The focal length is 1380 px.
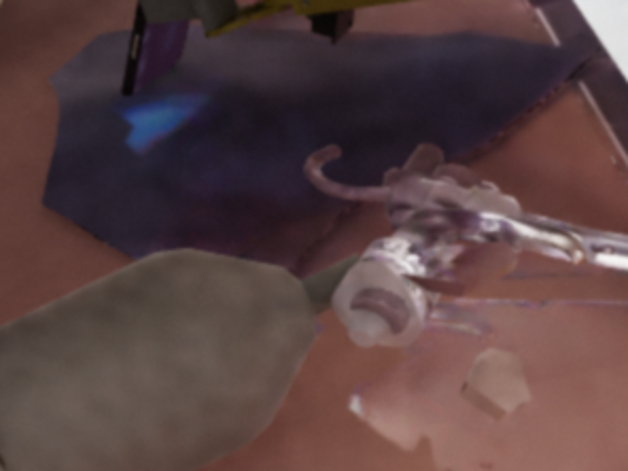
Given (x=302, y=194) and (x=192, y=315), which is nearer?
(x=192, y=315)

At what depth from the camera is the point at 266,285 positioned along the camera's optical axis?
1.803 feet

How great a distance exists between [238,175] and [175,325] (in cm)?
31.1

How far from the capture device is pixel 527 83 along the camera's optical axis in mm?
858

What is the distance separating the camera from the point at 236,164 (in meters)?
0.836

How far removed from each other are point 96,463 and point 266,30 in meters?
0.597

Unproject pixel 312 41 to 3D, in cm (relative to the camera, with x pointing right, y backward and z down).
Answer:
(-0.1, -101.5, -14.1)

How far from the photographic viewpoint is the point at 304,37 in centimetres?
102.9

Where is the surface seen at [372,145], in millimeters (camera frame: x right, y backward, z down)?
(34, -826, -53)

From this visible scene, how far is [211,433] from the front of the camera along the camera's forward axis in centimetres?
53.4

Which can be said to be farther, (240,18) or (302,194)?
(240,18)

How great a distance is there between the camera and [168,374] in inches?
20.52

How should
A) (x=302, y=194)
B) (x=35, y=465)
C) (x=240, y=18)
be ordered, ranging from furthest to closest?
(x=240, y=18) > (x=302, y=194) > (x=35, y=465)

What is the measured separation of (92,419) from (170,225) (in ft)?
0.978

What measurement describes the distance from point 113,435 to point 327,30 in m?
0.421

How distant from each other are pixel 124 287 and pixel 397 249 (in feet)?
0.366

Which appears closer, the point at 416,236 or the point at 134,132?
the point at 416,236

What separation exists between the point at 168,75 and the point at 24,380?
48.9 cm

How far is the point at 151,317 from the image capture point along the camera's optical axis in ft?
1.729

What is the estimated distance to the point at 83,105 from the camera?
97.8 centimetres

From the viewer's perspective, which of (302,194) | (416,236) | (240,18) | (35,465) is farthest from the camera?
(240,18)

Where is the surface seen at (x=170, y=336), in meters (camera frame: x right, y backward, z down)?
(-0.055, -0.523, 0.038)

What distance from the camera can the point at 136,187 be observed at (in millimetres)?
856
